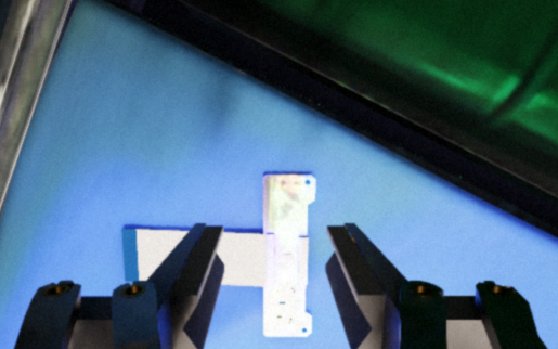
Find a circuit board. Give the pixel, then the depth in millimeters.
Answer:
[270,266], 229 millimeters

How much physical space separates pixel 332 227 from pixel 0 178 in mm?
238

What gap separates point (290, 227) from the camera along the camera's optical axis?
0.740 ft

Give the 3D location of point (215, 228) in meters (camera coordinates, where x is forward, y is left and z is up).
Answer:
(0.146, 0.027, -0.023)

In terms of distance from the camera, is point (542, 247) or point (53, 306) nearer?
point (53, 306)

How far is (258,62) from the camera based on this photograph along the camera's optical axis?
249 millimetres

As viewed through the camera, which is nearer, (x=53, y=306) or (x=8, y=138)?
(x=53, y=306)

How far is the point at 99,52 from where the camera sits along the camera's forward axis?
203 millimetres

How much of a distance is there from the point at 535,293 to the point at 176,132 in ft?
0.863

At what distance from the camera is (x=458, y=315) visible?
8.5cm

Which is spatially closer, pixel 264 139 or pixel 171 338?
pixel 171 338

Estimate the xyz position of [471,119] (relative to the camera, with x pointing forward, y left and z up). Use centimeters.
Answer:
(25.4, -13.7, 3.9)

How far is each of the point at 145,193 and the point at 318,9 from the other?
16.2 cm

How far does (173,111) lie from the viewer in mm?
211

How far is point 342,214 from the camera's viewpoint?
0.228 meters

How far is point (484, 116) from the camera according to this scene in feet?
0.818

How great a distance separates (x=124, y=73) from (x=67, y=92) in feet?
0.120

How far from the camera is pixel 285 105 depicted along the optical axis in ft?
0.700
